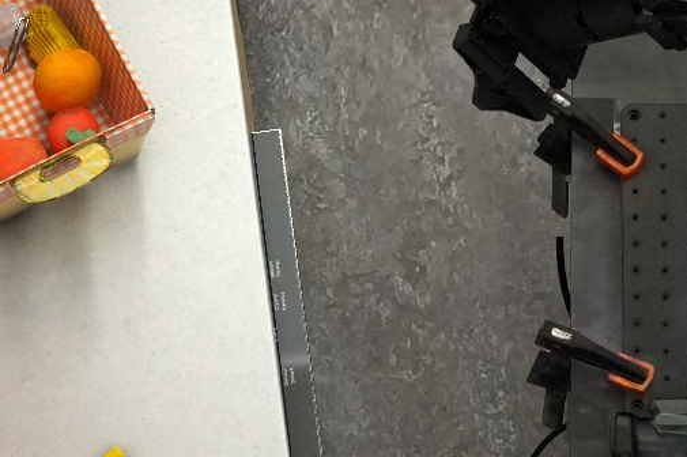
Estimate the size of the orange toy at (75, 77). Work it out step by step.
True span: about 5.9 cm
Endpoints: (32, 86), (101, 72)
Span in pixels = sqrt((101 - 32)^2 + (86 - 72)^2) = 70 px
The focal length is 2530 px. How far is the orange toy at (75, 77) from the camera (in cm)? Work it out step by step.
Distance from the camera = focal length * true span / span in pixels = 2530 * 5.9 / 70 = 213.2 cm
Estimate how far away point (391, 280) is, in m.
3.065
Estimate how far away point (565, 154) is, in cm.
236.4
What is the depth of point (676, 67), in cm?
234.3
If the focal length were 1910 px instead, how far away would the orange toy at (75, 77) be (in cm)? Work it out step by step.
Distance from the camera = focal length * true span / span in pixels = 1910 * 5.9 / 70 = 161.0 cm
